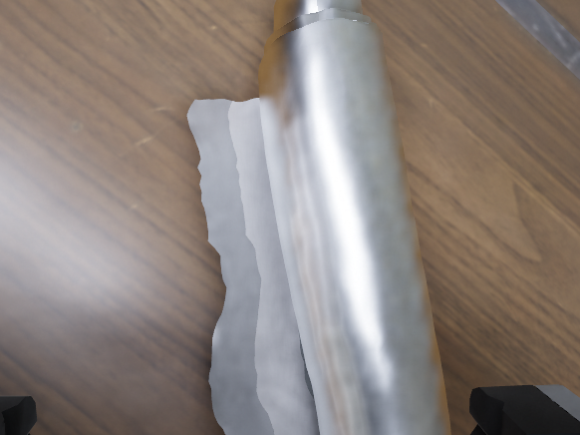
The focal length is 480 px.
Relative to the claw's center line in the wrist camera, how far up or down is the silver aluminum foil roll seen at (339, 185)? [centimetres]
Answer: up by 3.9 cm
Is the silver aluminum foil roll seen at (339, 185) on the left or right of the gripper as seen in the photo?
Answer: right
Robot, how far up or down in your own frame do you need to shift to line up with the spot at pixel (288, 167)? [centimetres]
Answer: up by 4.4 cm
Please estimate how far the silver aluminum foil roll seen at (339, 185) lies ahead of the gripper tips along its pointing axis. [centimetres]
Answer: 7.9 cm
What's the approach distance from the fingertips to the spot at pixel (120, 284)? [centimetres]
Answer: 10.5 cm
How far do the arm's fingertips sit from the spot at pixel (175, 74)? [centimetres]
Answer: 15.5 cm
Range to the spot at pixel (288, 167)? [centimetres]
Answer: 17.4 cm
